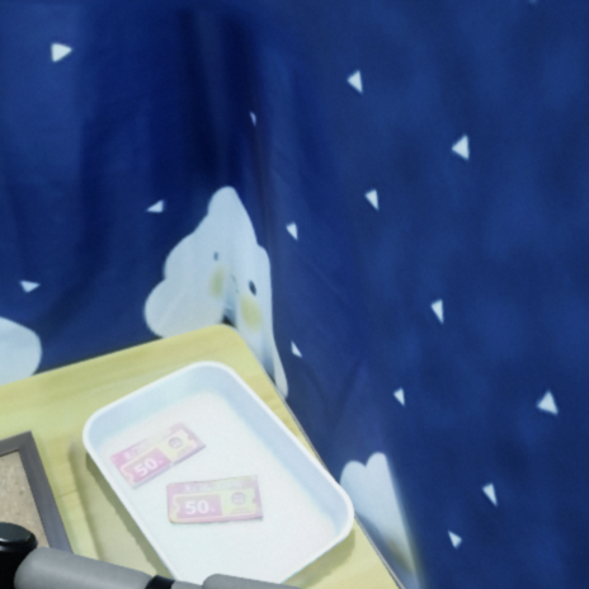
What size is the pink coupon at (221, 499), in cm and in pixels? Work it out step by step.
Real size ≈ 12.7 cm
Edges: (169, 505), (260, 496)
Apparent size = √((260 − 169)² + (505 − 496)²) = 91 px
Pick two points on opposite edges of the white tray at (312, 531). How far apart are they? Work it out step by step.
Real size ≈ 25.8 cm
Edges: (140, 530), (289, 429)
Apparent size = √((289 − 140)² + (530 − 429)²) = 180 px
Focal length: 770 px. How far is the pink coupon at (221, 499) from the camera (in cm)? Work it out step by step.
Distance = focal length × real size / apparent size = 770 × 12.7 / 91 = 107.5 cm
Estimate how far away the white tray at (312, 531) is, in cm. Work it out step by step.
Distance = focal length × real size / apparent size = 770 × 25.8 / 180 = 110.4 cm
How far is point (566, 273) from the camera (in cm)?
60.2
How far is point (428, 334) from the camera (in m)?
0.797
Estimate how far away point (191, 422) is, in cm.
117.7
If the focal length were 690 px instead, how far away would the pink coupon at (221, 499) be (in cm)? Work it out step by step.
Distance = focal length × real size / apparent size = 690 × 12.7 / 91 = 96.3 cm
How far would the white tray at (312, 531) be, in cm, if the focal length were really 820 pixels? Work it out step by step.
Distance = focal length × real size / apparent size = 820 × 25.8 / 180 = 117.5 cm
